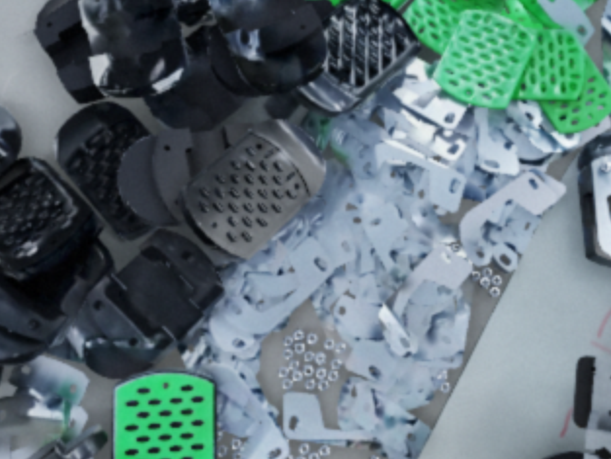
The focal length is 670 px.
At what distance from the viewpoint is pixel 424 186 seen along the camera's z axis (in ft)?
1.67

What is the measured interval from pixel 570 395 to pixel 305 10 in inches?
13.01

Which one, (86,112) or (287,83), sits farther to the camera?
(86,112)

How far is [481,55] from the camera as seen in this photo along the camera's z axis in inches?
20.08

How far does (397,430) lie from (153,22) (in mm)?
338

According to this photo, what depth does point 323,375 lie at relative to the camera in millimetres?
472

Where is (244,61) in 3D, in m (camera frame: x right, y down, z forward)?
(-0.041, -0.116, 0.463)

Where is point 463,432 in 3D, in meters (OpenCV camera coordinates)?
(0.111, 0.141, 0.465)

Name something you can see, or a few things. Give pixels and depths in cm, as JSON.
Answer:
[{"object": "steel bracket", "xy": [256, 323], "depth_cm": 47.6}]

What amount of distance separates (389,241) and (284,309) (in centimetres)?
9.1

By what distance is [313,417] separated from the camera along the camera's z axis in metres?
0.47

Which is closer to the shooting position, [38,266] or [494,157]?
[38,266]

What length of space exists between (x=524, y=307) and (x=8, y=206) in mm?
374

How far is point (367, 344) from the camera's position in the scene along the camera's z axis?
1.549 feet

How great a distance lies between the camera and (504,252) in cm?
48.9

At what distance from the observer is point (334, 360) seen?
0.48 m

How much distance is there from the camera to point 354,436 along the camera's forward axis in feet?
1.52
